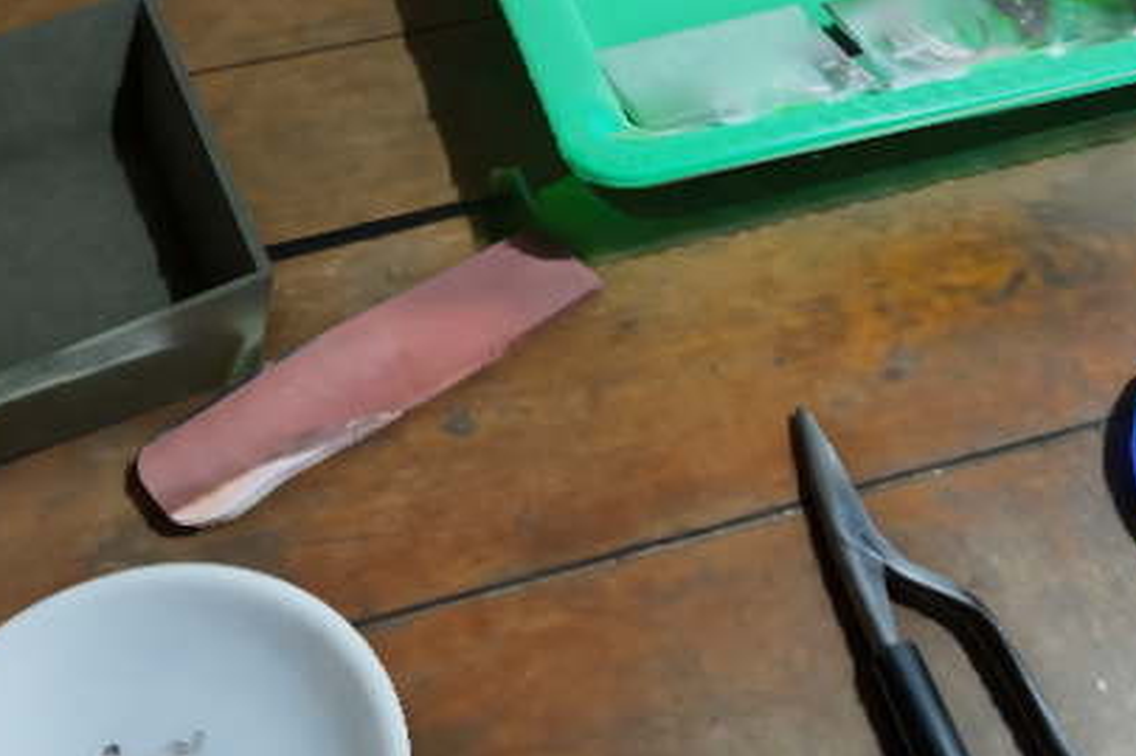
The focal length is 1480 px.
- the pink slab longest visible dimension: 0.118 meters
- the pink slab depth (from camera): 0.359 meters
